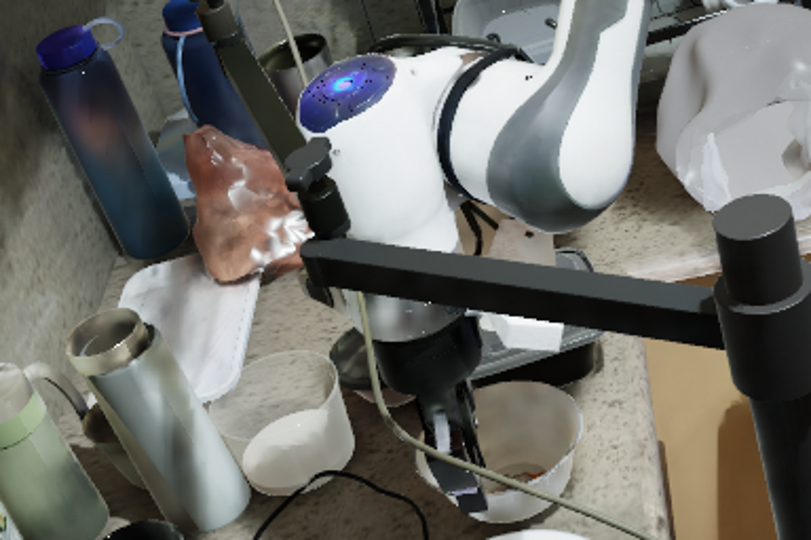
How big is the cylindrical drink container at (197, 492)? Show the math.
Actual span ≈ 23.0 cm
Opposite edges: (95, 313), (223, 527)
Span in the image = √((223 - 95)² + (527 - 313)²) = 249 px
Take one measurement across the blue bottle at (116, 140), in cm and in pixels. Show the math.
Actual span ≈ 8.7 cm
Opposite edges: (74, 155), (147, 131)
Span in the image = √((147 - 74)² + (155 - 131)²) = 77 px
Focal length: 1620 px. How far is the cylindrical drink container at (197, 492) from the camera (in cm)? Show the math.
Distance from the camera = focal length × actual span / span in the image = 1620 × 23.0 / 249 = 149.6 cm
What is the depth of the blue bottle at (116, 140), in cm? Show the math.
Distance from the camera = focal length × actual span / span in the image = 1620 × 8.7 / 77 = 183.0 cm
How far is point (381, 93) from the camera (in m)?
1.01
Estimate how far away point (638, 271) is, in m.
1.61
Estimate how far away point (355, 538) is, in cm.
142.3
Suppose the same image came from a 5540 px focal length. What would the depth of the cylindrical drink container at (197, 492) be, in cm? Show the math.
Distance from the camera = focal length × actual span / span in the image = 5540 × 23.0 / 249 = 511.7 cm
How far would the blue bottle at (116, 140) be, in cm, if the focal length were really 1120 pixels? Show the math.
Distance from the camera = focal length × actual span / span in the image = 1120 × 8.7 / 77 = 126.5 cm
